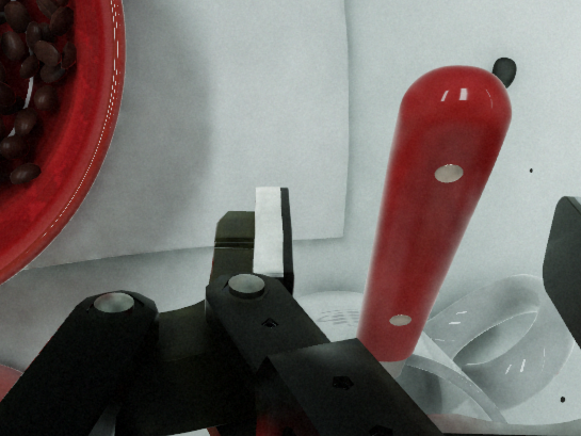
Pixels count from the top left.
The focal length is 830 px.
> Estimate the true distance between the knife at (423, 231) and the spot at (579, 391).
7.6 inches
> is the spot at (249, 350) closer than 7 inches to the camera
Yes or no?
yes
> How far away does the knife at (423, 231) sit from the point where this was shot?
5.8 inches
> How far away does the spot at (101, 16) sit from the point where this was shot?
9.3 inches
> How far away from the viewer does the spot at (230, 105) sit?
11.5 inches
